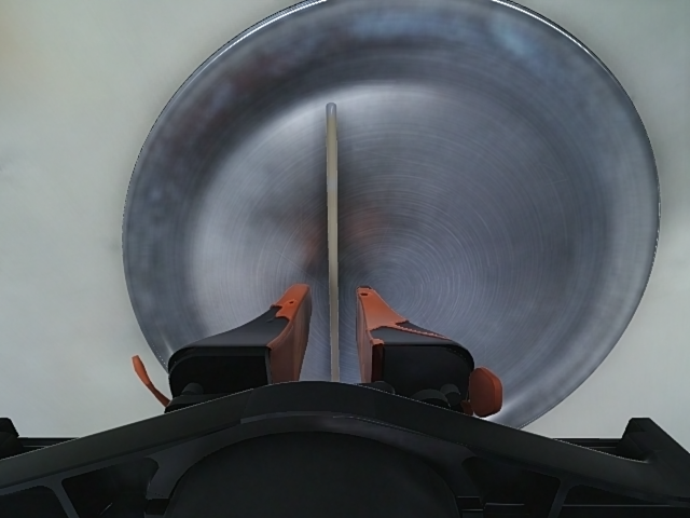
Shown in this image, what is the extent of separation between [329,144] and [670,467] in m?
0.136

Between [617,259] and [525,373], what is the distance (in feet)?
0.282

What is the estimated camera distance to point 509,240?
156 millimetres

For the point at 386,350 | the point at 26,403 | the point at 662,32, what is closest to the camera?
the point at 386,350

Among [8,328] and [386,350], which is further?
[8,328]

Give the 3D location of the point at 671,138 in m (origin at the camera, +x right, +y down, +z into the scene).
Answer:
(0.149, -0.055, 0.137)

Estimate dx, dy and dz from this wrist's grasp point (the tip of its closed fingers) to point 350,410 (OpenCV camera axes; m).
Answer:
(0.007, 0.001, -0.096)

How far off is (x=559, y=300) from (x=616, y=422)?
0.414 feet

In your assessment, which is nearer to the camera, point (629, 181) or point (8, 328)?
point (629, 181)

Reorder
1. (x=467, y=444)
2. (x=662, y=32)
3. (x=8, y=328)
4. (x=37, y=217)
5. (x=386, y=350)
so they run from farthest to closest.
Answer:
(x=8, y=328) → (x=37, y=217) → (x=662, y=32) → (x=386, y=350) → (x=467, y=444)

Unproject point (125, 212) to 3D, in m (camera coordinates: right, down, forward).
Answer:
(-0.096, -0.021, 0.131)

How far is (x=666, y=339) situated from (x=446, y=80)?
0.208 metres

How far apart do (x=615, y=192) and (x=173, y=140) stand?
0.199 m

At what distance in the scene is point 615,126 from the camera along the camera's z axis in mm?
124

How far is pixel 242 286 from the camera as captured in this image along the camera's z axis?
0.542ft

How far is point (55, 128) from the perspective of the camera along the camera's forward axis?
0.434 feet

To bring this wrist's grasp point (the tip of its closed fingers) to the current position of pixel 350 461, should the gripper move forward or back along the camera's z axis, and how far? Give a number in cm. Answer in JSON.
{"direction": "back", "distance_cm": 10.0}

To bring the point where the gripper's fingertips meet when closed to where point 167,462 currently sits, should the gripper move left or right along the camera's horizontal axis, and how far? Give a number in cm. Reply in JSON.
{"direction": "left", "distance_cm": 2.5}

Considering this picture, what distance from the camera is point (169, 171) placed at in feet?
0.435

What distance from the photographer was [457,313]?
17.4 centimetres

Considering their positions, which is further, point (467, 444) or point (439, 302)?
point (439, 302)

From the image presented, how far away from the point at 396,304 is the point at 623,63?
14.6 centimetres

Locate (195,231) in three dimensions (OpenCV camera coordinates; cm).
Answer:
(-7.6, -1.4, 15.1)

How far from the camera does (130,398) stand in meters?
0.200

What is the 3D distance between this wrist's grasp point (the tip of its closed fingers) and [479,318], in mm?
91

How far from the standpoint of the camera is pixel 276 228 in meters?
0.152

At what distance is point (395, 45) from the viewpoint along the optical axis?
0.387 feet
